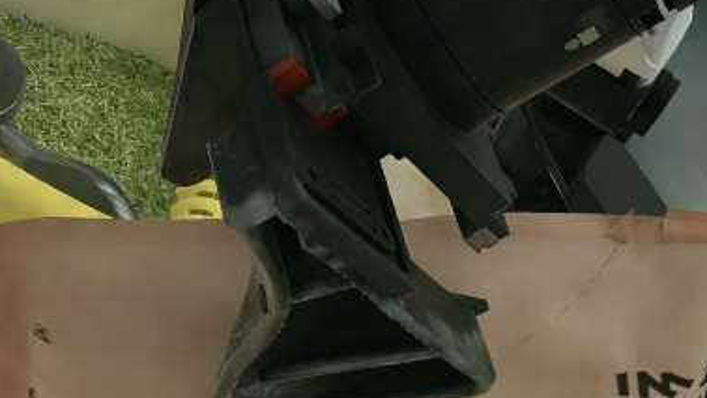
* **the green litter seen at (139, 154) range from camera:** 725 millimeters
* **direct distance the green litter seen at (139, 154)–pixel (642, 197):** 348 millimeters
* **measured depth of pixel (337, 64):** 269 millimeters
* **camera-to-pixel (165, 94) distance:** 771 millimeters
* **which nearer pixel (115, 335) or pixel (446, 169):** pixel (446, 169)
* **depth reading for pixel (642, 197):** 874 millimeters
* **which nearer pixel (363, 385) or pixel (704, 120):** pixel (363, 385)
